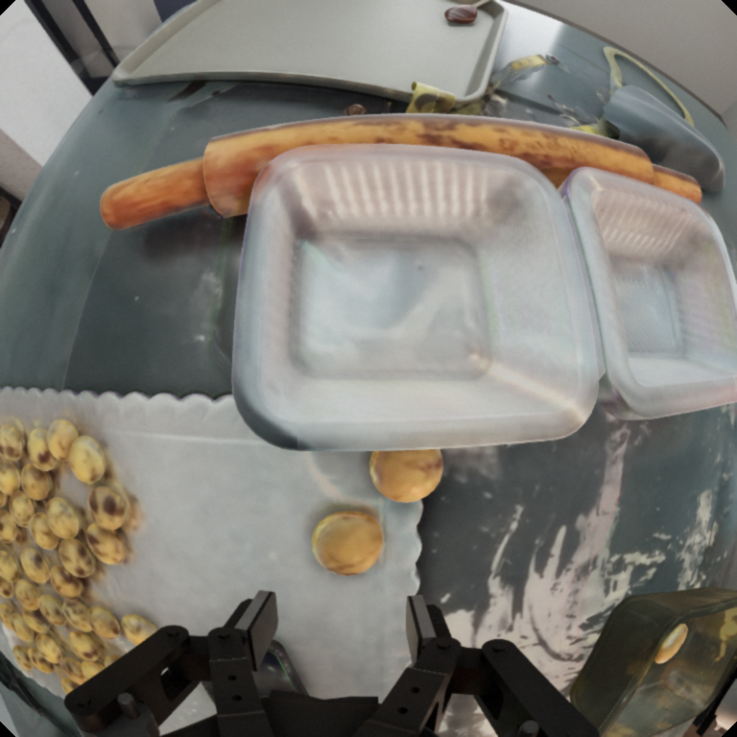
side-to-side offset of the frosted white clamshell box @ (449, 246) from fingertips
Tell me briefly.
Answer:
From here, 6.1 centimeters to the right.
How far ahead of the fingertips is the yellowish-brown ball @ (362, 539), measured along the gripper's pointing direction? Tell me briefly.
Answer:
3.7 centimeters along the approach axis.
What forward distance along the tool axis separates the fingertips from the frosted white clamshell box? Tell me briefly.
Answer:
Still 4.0 centimeters.
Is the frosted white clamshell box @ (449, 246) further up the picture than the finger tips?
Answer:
Yes.
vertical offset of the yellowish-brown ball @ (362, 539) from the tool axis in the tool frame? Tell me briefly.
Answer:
Approximately 2.5 centimeters up.
